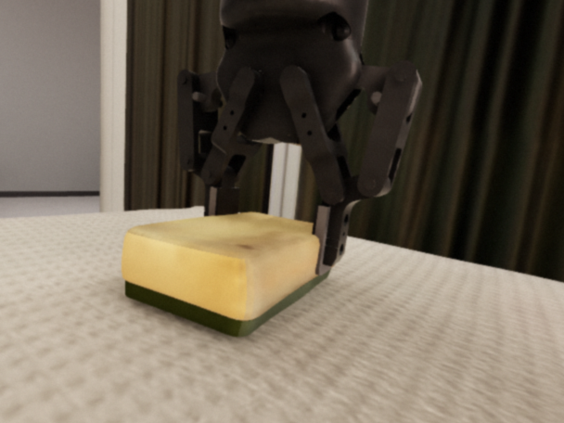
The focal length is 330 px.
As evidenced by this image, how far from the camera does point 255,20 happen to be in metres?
0.162

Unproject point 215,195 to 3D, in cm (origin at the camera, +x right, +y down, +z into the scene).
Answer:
(-4.0, -1.0, 20.0)

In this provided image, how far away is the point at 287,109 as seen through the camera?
0.174 metres

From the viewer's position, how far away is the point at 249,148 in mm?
206

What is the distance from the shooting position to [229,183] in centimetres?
20.9

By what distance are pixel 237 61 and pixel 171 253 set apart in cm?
11.4

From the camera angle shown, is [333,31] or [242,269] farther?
[333,31]

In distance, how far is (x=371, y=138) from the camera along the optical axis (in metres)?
0.154

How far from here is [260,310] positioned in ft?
0.410

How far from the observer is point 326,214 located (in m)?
0.168

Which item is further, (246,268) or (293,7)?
(293,7)

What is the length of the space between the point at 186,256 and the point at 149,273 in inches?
0.88

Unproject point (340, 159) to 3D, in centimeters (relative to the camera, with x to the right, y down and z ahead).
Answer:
(3.1, -2.8, 18.1)

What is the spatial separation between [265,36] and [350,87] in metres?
0.052

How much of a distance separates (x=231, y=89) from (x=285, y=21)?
4.1 cm

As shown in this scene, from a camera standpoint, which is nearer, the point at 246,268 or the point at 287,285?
the point at 246,268

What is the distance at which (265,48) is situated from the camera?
0.580ft
